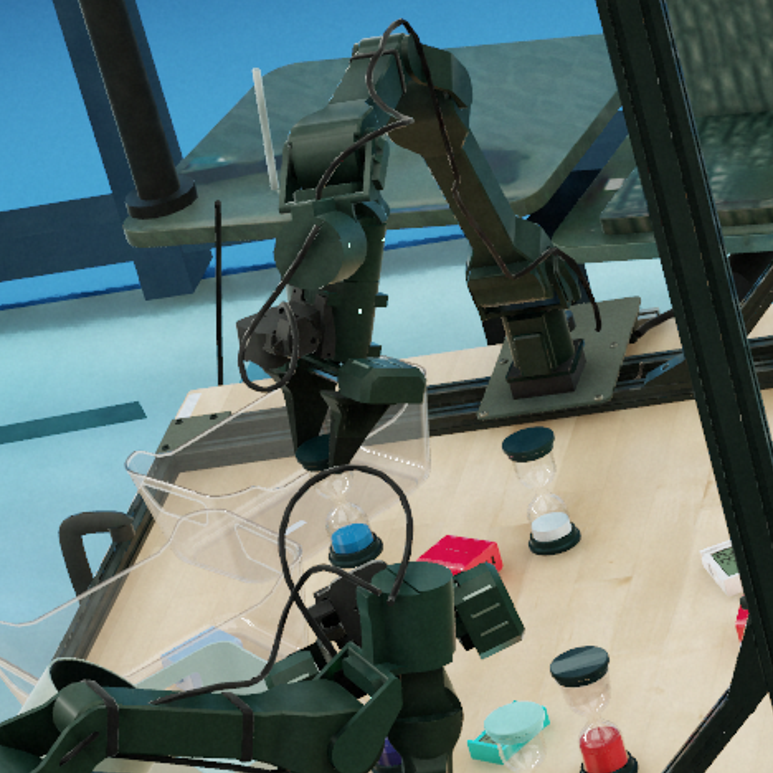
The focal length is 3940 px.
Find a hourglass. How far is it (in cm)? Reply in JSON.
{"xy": [527, 461], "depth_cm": 332.5}
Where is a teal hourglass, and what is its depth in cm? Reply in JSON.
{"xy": [517, 717], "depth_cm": 291.9}
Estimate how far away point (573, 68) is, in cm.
439.6
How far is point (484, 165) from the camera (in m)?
3.442
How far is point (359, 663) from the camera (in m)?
2.750
